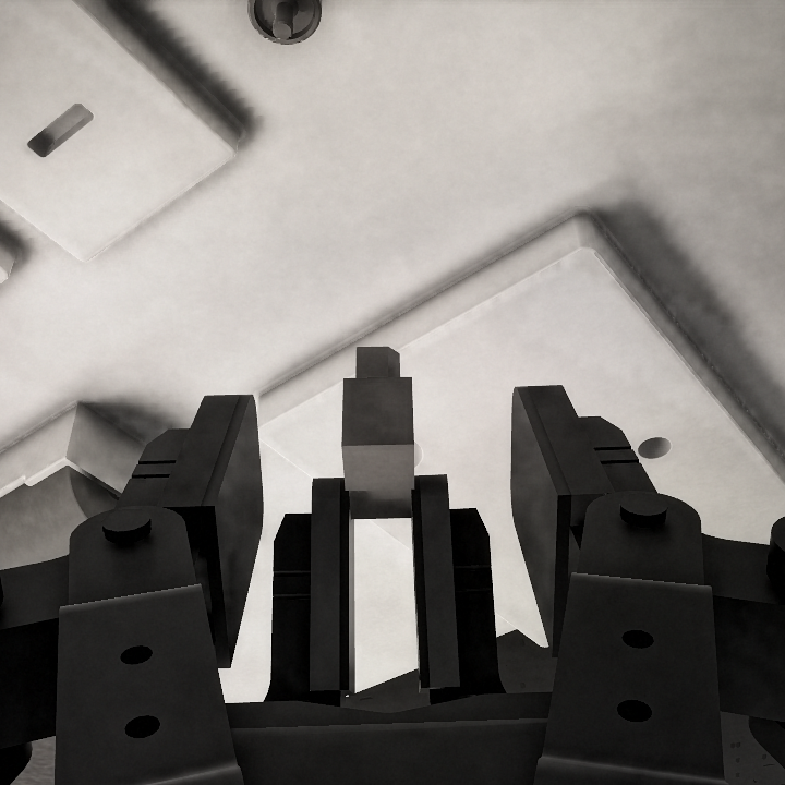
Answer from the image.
**Question:** How much further along its pointing direction must the tool tip go to reach the level of the small grey block at (364, 396)?
**Answer:** about 3.6 centimetres

**Question:** Tell me the sideways distance I'd have to cover to line up with the small grey block at (364, 396).
**Answer:** 0.3 centimetres left

